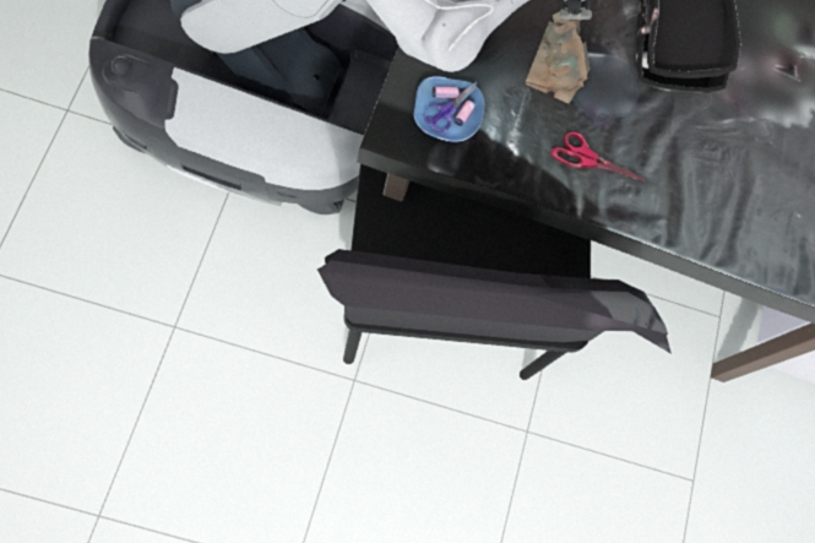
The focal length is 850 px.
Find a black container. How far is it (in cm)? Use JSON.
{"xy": [670, 36], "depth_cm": 163.1}
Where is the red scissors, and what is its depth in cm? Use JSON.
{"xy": [586, 162], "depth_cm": 155.7}
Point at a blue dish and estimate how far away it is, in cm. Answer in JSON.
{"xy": [477, 115], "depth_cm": 154.3}
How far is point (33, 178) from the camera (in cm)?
214.0
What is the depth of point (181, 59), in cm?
206.5
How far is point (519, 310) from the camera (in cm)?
127.0
